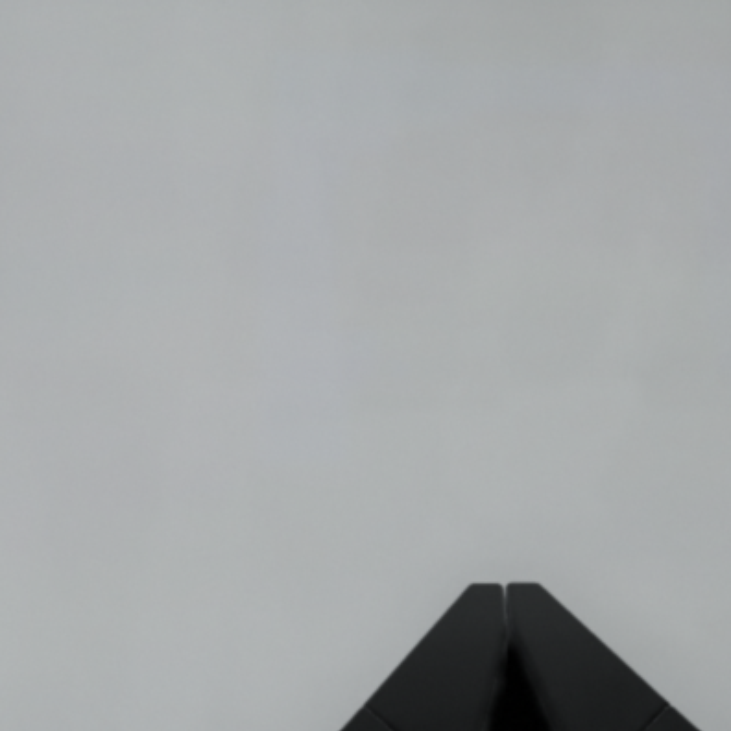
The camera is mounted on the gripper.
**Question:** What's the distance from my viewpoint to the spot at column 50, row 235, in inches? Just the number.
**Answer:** 7.3

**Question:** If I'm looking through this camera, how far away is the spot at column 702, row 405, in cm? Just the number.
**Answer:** 16.7

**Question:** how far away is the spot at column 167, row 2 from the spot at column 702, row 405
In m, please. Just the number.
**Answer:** 0.129

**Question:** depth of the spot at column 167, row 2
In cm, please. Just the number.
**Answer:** 19.4

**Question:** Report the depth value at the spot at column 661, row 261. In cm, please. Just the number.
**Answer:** 17.3

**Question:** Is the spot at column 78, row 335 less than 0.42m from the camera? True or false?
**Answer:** true

